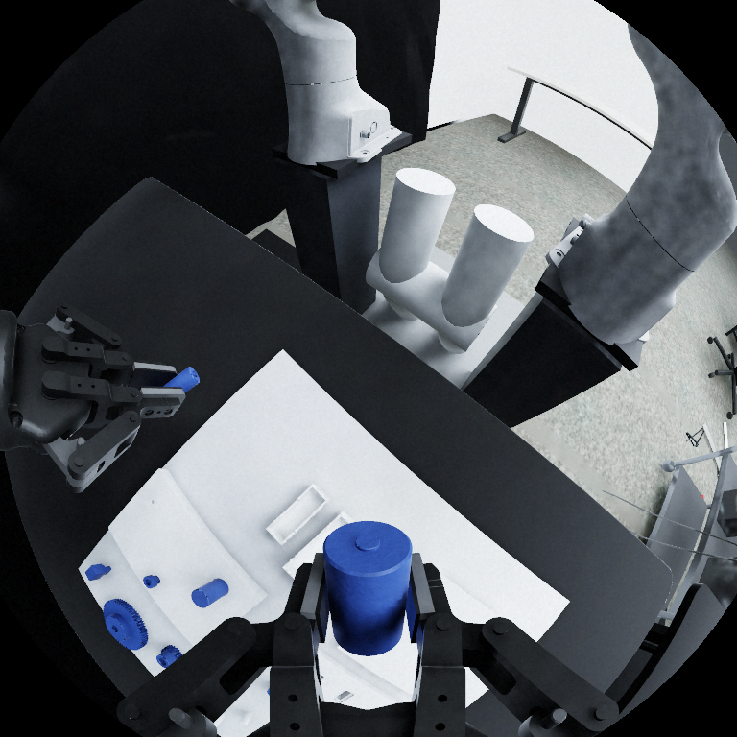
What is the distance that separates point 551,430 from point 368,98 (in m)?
1.174

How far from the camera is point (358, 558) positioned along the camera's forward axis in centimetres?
8.7

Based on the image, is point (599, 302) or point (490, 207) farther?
point (490, 207)

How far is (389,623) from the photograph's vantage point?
8.5cm

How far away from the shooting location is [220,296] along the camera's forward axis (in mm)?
311

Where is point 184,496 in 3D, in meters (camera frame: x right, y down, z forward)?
(-0.169, 0.118, 0.220)

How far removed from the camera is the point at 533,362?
0.402 metres

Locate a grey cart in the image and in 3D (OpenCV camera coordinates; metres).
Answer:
(670,510), at (1.312, 0.615, 0.702)

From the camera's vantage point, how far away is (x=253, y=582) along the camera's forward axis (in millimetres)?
192

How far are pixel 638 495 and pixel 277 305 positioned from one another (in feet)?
5.106

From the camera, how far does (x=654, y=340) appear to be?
115.6 centimetres

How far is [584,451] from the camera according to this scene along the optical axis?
94.9cm

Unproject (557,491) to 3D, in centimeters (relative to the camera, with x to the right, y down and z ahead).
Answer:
(18.1, 11.9, 23.0)

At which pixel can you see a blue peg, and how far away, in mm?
[202, 596], 148 mm

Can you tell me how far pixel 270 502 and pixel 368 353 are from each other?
162mm

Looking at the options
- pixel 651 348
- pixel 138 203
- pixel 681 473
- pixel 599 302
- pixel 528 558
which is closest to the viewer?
pixel 528 558

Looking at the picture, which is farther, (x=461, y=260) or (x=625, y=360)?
(x=461, y=260)

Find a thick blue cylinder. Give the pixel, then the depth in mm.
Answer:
(359, 547), 92 mm

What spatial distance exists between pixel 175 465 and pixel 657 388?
1.902 meters

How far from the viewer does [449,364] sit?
823 mm
